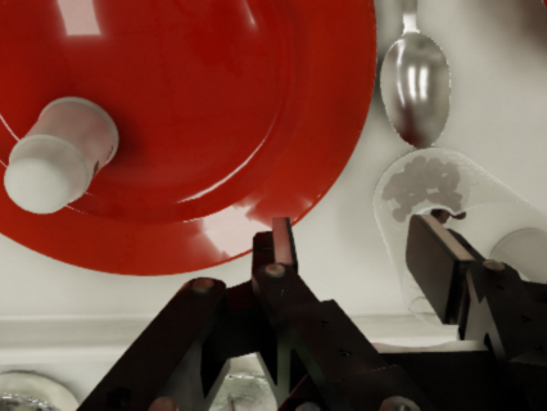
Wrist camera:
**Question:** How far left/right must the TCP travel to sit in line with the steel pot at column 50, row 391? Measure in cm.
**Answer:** Left by 20.2 cm

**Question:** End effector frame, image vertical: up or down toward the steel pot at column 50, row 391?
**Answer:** Down

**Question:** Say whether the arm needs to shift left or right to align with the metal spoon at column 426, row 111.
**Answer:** Right

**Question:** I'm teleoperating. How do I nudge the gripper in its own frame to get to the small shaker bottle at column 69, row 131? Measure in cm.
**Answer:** Left by 12.6 cm, up by 2.5 cm, forward by 7.5 cm

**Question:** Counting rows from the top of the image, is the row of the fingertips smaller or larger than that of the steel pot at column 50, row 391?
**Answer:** Smaller

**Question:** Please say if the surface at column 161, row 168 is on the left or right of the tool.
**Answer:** Left

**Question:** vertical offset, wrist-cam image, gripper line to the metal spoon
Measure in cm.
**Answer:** Up by 2.8 cm

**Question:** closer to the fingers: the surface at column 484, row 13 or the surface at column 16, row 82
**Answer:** The surface at column 484, row 13

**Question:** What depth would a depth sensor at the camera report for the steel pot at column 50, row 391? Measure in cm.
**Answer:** About 37.2 cm

